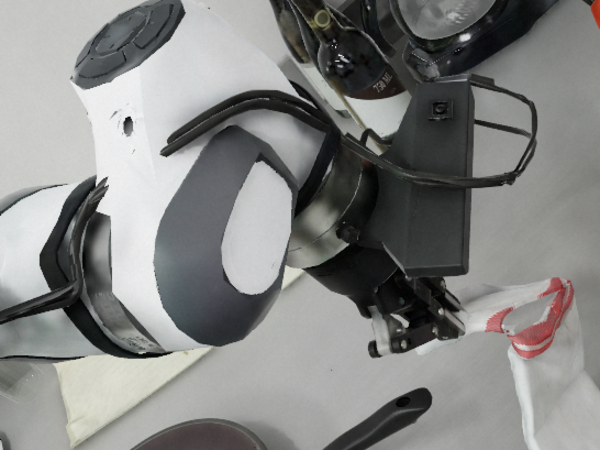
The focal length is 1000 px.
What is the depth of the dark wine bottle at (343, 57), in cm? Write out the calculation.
Real span ≈ 7.2 cm
Edge pixels: (322, 73), (371, 37)
Span in the image = sqrt((371 - 322)^2 + (73 - 37)^2) = 61 px
Depth = focal length * real span / span in the image = 1000 * 7.2 / 61 = 118.0 cm
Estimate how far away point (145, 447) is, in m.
1.13
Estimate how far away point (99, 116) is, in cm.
48.8
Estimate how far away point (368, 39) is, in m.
1.17
